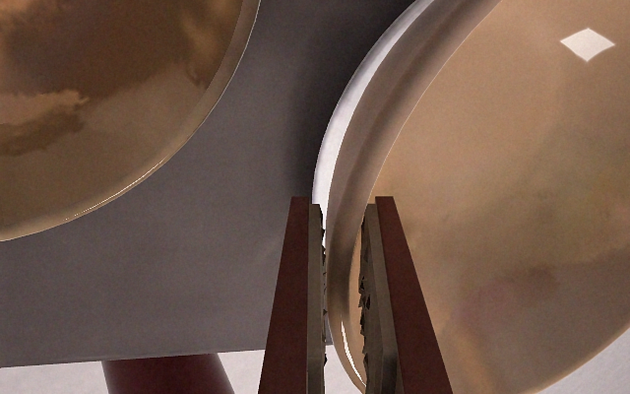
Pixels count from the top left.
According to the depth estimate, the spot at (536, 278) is 191 millimetres from the camera.
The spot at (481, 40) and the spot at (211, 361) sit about 608 millimetres from each other.
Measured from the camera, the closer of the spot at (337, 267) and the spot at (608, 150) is the spot at (337, 267).
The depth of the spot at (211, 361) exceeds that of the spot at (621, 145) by 514 millimetres.
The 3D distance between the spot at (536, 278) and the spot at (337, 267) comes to 101 millimetres.
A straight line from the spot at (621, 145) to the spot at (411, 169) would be 67 millimetres long.
